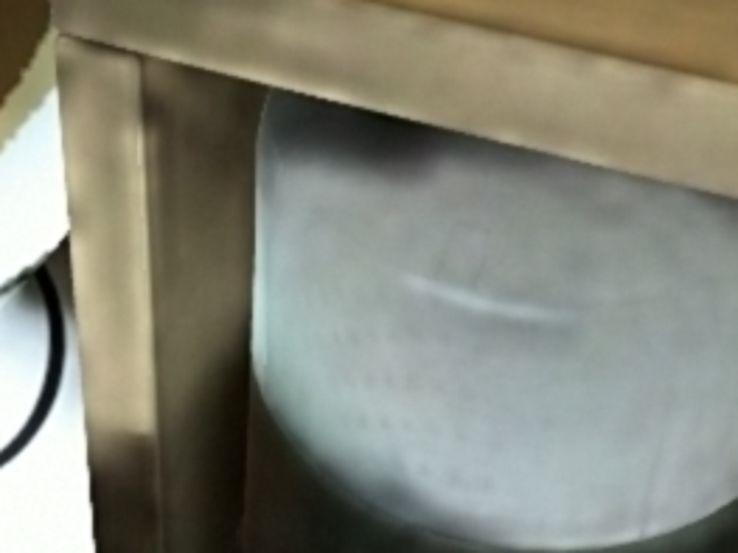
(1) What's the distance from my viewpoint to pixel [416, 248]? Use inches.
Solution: 5.2 inches
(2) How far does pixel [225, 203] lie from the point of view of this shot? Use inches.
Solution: 5.8 inches
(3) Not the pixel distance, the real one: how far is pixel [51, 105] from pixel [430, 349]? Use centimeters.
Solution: 3.7 centimeters
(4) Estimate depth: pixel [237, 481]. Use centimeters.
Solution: 16.6 centimeters
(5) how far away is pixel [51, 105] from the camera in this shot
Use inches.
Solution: 6.1 inches
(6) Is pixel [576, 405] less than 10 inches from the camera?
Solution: Yes
